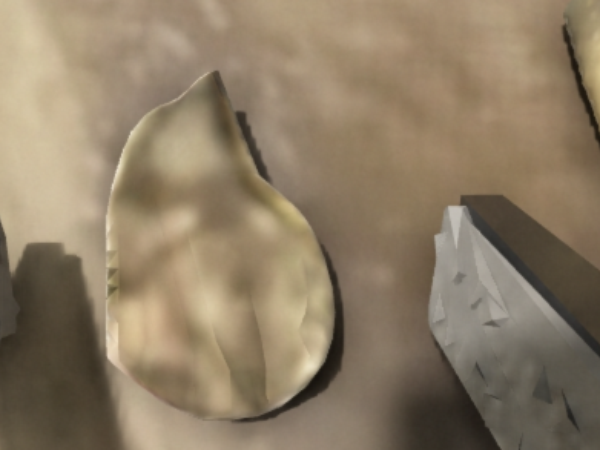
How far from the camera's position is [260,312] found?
69 mm

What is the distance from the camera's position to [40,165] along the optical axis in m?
0.083

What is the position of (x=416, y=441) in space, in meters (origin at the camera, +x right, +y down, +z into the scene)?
(0.013, 0.025, 0.076)

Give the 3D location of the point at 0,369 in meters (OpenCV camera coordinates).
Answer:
(-0.035, 0.017, 0.073)

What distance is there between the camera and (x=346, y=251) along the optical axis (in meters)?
0.083

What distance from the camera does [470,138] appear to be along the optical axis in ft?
0.301

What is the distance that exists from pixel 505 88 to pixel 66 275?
0.066 meters

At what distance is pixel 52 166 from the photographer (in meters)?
0.083

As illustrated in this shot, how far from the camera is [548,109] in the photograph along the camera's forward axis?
9.5 cm

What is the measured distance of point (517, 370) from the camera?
5.2 cm

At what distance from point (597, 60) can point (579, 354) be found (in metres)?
0.057

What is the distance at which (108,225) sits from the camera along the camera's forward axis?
7.4cm

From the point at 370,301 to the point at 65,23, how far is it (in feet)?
0.194

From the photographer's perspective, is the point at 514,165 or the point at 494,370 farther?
the point at 514,165

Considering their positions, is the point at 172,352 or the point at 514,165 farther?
the point at 514,165

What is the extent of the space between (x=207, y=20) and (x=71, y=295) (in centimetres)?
4.5

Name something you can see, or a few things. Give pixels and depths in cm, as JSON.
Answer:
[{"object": "wood chip", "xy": [189, 284], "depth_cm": 6.9}]
